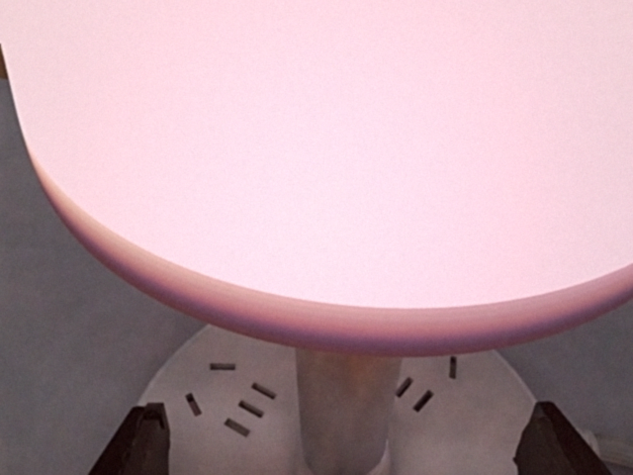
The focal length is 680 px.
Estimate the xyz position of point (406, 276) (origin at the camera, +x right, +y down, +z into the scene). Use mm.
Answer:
(7, 3, 55)

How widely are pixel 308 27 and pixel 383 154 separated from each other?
0.010 meters

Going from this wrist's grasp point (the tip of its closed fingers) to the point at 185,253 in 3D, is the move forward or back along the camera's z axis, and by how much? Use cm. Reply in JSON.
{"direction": "back", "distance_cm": 5.9}

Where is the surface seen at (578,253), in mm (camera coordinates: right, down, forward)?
(22, 1, 56)

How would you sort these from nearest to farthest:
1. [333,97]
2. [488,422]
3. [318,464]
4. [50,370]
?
[333,97] → [318,464] → [488,422] → [50,370]

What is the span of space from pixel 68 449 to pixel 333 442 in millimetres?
101

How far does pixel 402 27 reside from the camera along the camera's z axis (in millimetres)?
43

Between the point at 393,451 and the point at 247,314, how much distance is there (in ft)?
0.415

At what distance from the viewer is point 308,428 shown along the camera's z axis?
0.487 feet

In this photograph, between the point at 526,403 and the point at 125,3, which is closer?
the point at 125,3

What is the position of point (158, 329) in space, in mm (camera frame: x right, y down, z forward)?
(-55, 32, 236)

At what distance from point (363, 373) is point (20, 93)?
0.080 meters

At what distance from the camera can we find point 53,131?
0.061 m

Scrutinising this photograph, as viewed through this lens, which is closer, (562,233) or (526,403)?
(562,233)

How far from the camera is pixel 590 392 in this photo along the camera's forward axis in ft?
0.728

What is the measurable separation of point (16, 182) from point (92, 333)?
89 mm

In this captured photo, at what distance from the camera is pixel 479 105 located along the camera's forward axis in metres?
0.045

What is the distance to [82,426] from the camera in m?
0.211

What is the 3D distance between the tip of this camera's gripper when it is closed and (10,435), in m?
0.137

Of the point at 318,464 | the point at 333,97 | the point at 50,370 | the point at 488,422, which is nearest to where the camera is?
the point at 333,97

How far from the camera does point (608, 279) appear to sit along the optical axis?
0.061 meters

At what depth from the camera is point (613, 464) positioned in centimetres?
20.6

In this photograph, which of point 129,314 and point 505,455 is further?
point 129,314

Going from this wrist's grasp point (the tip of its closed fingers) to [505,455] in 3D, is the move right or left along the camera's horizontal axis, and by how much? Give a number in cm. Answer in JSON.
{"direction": "right", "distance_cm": 4.4}

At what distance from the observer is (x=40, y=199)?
0.278 meters

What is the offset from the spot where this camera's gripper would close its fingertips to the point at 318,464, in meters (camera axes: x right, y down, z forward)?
(-0.004, 0.019, 0.039)

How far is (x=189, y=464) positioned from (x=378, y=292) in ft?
0.436
